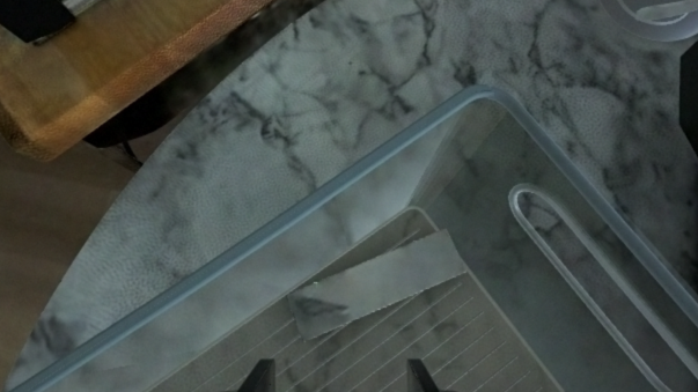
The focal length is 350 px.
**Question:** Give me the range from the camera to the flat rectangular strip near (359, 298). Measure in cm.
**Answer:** 18.8 centimeters

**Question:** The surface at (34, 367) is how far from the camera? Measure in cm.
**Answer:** 19.8 centimeters

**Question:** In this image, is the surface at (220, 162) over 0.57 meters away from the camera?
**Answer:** No

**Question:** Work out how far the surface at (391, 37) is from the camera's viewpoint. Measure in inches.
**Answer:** 10.0 inches

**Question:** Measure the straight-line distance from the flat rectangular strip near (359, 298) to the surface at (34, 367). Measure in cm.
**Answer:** 19.1 centimeters

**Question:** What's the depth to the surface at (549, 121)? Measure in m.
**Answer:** 0.236 meters

